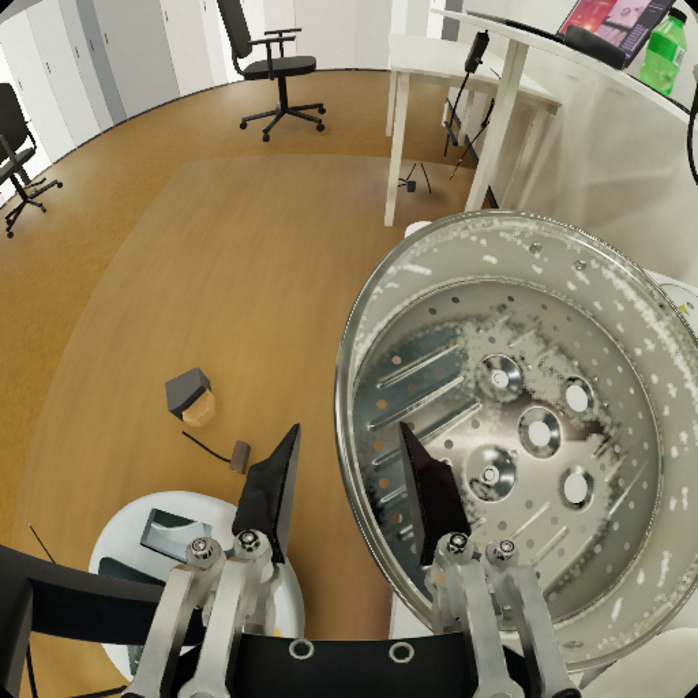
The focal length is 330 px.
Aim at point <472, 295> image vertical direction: Up.
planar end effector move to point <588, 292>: Right 21.9 cm / up 2.8 cm.
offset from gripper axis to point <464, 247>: Right 8.7 cm / up 5.7 cm.
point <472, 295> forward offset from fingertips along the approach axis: 15.3 cm.
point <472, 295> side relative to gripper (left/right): Right.
